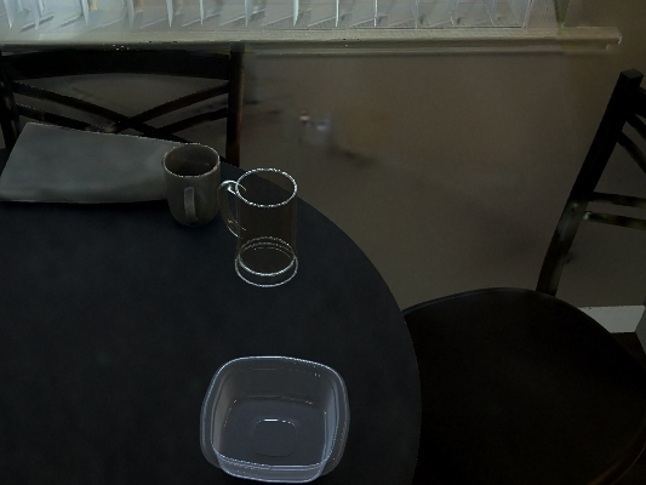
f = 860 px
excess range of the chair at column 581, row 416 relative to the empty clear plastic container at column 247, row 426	0.39 metres
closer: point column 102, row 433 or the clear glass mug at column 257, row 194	point column 102, row 433
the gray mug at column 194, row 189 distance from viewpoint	1.31 metres
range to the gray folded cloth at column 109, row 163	1.45 metres
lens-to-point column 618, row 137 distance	1.59 metres
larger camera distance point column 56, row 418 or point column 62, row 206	point column 62, row 206
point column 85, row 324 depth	1.22 metres
